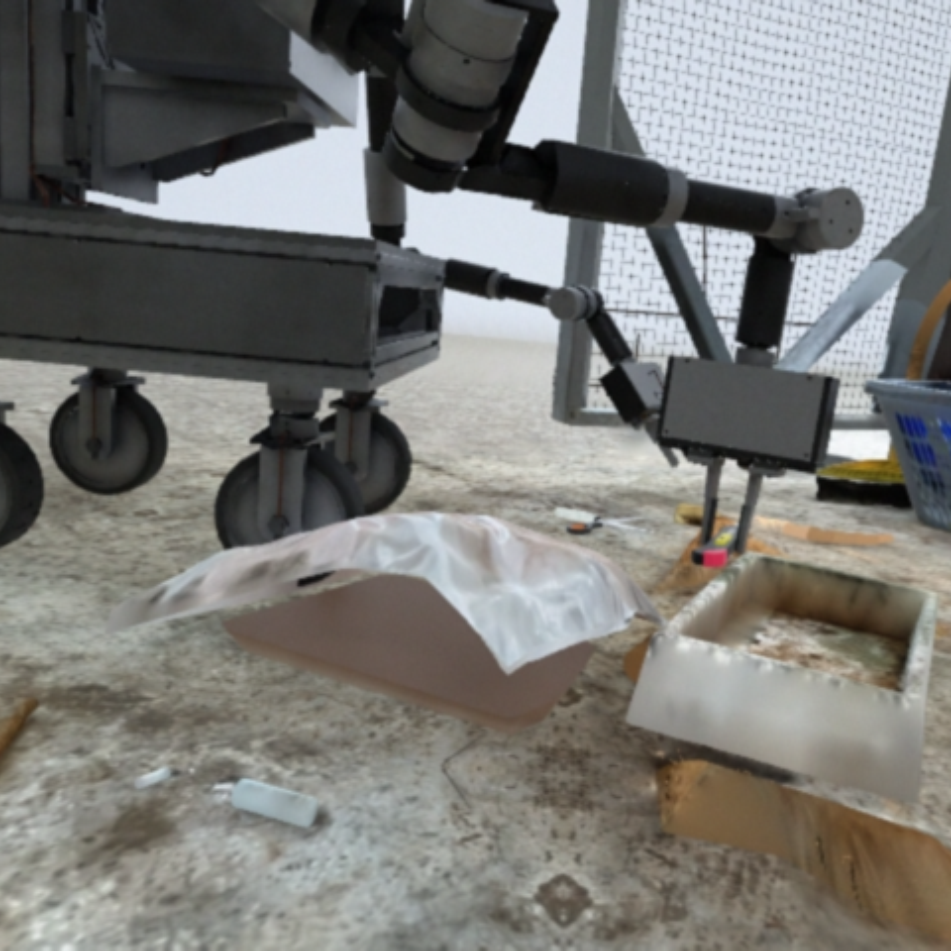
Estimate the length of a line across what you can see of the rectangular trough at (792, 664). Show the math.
Actual size ≈ 21.2 cm
Edge pixels: (657, 631), (927, 698)
Size in the image = √((927 − 657)² + (698 − 631)²) = 278 px
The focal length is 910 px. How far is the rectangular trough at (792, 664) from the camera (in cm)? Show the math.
Depth = focal length × actual size ÷ size in the image = 910 × 21.2 ÷ 278 = 69.4 cm
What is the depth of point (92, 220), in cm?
81.8
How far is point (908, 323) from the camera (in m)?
1.929
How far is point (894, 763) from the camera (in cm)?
67.2
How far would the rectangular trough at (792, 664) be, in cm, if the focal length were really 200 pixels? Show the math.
Depth = focal length × actual size ÷ size in the image = 200 × 21.2 ÷ 278 = 15.3 cm
